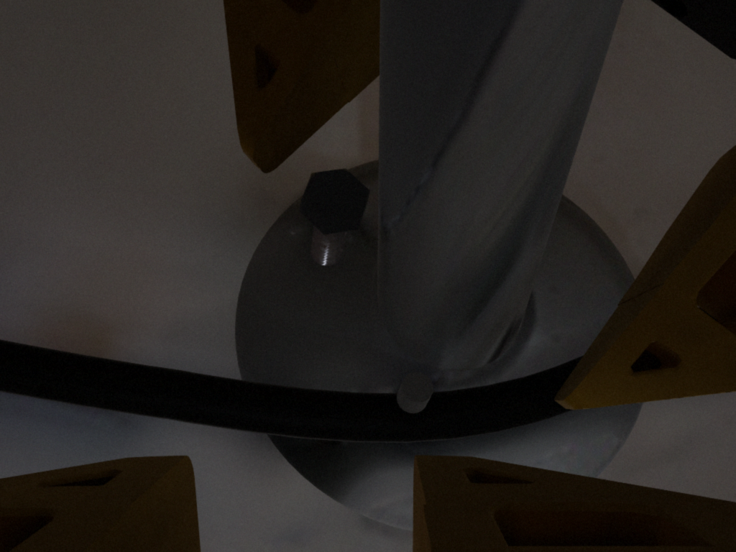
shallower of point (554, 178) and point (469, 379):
point (554, 178)
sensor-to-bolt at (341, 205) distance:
13.8 centimeters
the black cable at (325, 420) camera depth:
13.1 centimeters
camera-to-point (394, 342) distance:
14.4 centimeters
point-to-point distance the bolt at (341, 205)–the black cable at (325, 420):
3.5 centimeters
